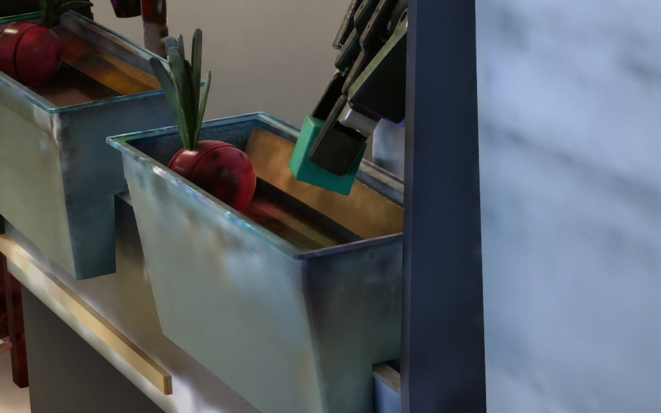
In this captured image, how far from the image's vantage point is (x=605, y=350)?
93.9 centimetres

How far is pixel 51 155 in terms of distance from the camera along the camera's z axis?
1.37 meters

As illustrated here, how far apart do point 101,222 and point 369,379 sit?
353mm

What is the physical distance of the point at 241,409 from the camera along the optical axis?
1253mm

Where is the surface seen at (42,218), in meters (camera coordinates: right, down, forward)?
(-0.187, 0.008, 1.427)

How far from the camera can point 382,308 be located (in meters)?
1.07

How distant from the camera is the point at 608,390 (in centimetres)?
94.3

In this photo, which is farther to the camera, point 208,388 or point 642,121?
point 208,388

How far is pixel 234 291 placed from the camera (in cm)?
113.8

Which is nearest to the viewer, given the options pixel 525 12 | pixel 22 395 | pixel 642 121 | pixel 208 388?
pixel 642 121

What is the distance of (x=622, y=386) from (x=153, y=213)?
0.38 metres

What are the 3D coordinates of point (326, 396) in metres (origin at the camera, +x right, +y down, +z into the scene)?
(-0.002, 0.093, 1.069)

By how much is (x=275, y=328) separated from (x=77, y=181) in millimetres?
306

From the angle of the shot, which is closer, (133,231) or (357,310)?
(357,310)

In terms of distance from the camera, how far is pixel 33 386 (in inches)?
66.11

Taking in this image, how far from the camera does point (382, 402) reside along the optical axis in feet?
3.52

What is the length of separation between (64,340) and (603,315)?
0.72 m
